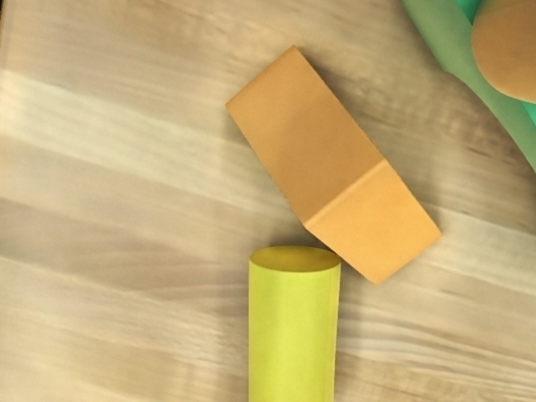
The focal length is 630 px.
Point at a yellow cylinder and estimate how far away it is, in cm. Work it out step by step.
Location: (289, 394)
Endpoints: (248, 343), (335, 343)
Span in the image = 335 - 248 = 87 px
Actual span ~ 3.7 cm
Depth = focal length * actual span / span in the image = 630 * 3.7 / 87 = 26.8 cm
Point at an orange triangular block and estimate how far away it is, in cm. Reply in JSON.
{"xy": [324, 174], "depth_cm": 22.7}
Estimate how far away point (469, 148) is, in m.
0.269
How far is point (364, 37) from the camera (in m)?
0.255
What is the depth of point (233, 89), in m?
0.260
